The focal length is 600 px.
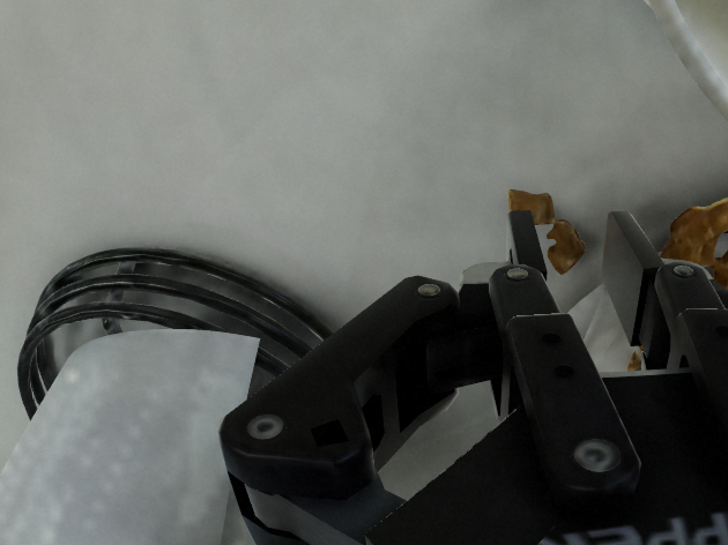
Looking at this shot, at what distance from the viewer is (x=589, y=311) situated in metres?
0.19

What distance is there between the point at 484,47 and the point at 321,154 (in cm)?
6.1

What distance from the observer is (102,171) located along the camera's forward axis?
20.2cm

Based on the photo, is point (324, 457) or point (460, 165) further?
point (460, 165)

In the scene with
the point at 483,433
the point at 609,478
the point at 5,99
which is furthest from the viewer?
the point at 483,433

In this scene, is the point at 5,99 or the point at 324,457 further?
the point at 5,99

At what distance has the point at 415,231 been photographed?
0.20 metres

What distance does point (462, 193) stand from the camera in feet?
0.62

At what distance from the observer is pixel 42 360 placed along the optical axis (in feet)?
0.85

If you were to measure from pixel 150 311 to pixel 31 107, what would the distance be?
0.281 ft

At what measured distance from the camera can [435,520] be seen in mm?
74

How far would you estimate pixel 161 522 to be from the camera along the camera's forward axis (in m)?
0.14

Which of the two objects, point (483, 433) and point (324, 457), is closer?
point (324, 457)

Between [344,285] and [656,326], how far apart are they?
11.8cm

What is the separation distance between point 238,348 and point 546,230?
0.11m

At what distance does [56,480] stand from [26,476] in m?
0.01

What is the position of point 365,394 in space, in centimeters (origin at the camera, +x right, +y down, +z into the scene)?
(0.0, 2.1, 10.1)

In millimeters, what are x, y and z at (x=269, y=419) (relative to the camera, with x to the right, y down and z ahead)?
(-14, 22, 88)

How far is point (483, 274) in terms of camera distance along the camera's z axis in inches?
5.35

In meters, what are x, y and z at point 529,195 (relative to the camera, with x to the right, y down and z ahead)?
(0.053, -0.024, 0.186)

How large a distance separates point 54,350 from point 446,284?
0.713 ft

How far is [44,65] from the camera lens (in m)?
0.18

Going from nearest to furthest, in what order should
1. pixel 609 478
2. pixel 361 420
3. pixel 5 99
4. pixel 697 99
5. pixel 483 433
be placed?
pixel 609 478 < pixel 361 420 < pixel 697 99 < pixel 5 99 < pixel 483 433
